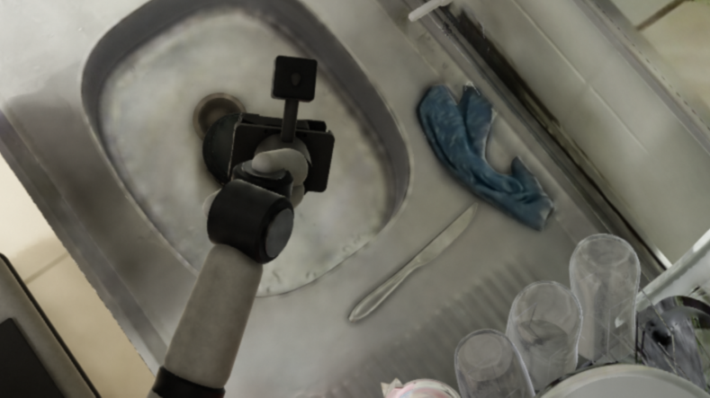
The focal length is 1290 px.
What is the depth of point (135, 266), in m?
1.453
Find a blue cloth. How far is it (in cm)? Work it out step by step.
Location: (458, 122)
Edge pixels: (437, 84), (518, 220)
Span in pixels = √((518 - 437)² + (220 - 84)²) = 158 px
Real span ≈ 18.6 cm
Distance = focal length × real span / span in pixels = 1290 × 18.6 / 158 = 151.9 cm
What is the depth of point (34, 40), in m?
1.544
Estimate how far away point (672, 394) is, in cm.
110.8
